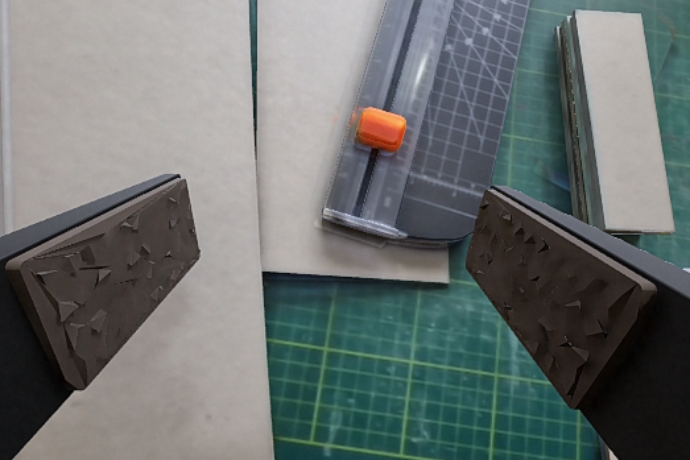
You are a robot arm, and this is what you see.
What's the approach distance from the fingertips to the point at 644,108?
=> 115 millimetres
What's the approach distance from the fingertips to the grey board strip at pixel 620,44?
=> 139 millimetres
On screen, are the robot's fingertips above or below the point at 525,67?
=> below
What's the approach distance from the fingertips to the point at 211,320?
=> 39 millimetres
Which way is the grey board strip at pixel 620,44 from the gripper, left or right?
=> right
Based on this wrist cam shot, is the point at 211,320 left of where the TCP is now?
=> yep
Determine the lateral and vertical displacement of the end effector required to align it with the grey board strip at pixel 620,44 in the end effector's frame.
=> right 175 millimetres and up 64 millimetres
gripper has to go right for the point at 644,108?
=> yep
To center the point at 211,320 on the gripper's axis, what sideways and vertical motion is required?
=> left 64 millimetres and down 71 millimetres
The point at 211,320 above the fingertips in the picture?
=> nope
